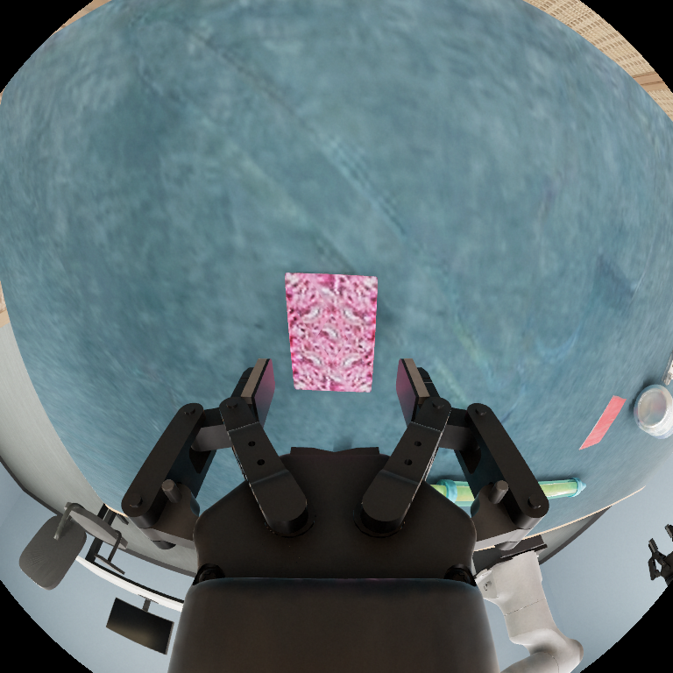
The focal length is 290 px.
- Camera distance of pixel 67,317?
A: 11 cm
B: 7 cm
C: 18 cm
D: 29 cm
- C
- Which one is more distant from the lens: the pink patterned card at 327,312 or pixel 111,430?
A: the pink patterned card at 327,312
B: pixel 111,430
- B
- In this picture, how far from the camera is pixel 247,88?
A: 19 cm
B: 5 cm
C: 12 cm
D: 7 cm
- C
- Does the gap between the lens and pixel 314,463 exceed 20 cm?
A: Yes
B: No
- B
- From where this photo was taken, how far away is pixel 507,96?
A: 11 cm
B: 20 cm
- A
